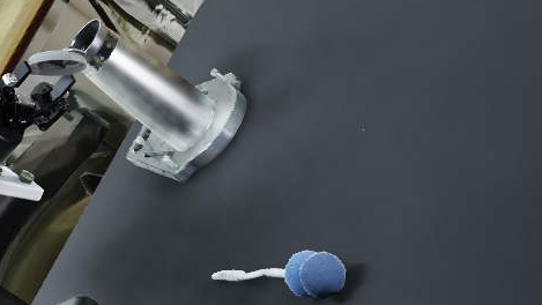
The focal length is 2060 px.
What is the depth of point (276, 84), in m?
3.07
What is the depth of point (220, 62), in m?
3.29
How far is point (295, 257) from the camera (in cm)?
258.7
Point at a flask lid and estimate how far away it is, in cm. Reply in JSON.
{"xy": [46, 60], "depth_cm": 290.6}
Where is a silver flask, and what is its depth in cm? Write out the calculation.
Position in the image: (134, 84)
Endpoints: (75, 35), (205, 133)
Size in the image = sqrt((205 - 75)^2 + (133 - 35)^2) = 163 px
Real size ≈ 24.7 cm
Depth = focal length * real size / size in the image = 2060 * 24.7 / 163 = 312.2 cm
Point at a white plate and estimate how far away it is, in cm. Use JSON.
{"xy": [228, 105], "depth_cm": 311.2}
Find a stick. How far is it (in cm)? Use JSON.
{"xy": [319, 270], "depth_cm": 253.1}
